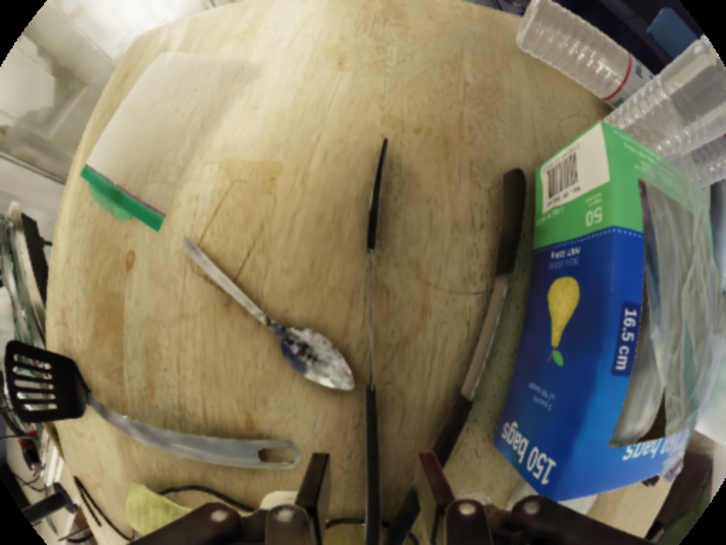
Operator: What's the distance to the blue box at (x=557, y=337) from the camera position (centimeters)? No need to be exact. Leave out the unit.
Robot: 13
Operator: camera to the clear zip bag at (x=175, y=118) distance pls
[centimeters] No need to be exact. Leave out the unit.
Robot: 19
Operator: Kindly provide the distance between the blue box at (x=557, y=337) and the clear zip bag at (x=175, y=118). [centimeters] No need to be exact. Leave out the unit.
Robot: 32
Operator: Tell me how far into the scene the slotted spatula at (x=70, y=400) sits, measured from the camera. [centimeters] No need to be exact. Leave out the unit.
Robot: 16
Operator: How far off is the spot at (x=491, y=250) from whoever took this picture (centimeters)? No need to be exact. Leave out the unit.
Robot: 17
